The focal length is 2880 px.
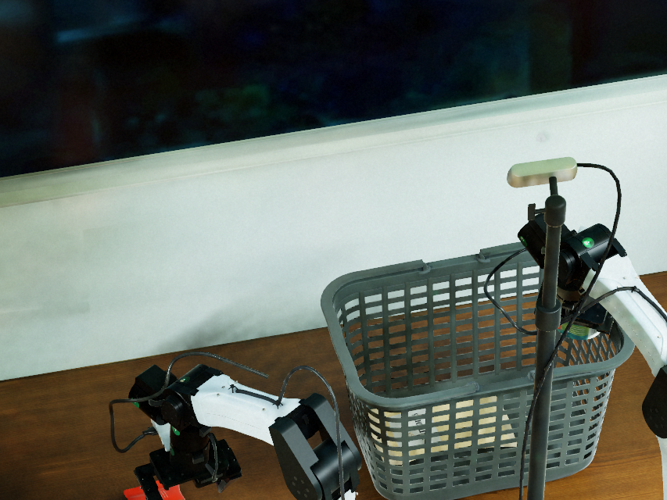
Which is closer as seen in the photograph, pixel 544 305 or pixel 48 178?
pixel 544 305

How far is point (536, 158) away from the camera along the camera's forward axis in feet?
15.148

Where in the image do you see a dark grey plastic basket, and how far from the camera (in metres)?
(449, 465), 4.359 metres

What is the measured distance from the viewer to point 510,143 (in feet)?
15.040

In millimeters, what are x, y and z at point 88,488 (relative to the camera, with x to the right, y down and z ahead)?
(-381, 372, 4477)

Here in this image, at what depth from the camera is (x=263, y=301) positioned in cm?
468.3

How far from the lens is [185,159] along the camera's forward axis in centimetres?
449.4

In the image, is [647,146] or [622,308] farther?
[647,146]

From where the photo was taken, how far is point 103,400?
462.6 centimetres

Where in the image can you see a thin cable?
[524, 455]

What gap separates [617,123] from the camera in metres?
4.609

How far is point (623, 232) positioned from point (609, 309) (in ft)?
2.499

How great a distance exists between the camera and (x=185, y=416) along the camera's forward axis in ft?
13.267

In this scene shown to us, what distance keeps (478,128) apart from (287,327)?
0.476 meters

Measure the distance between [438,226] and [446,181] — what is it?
0.092 m

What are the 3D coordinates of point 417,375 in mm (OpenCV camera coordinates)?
(133, 199, 4561)

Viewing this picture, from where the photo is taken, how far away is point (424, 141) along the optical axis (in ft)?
14.898

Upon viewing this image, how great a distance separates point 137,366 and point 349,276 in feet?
1.503
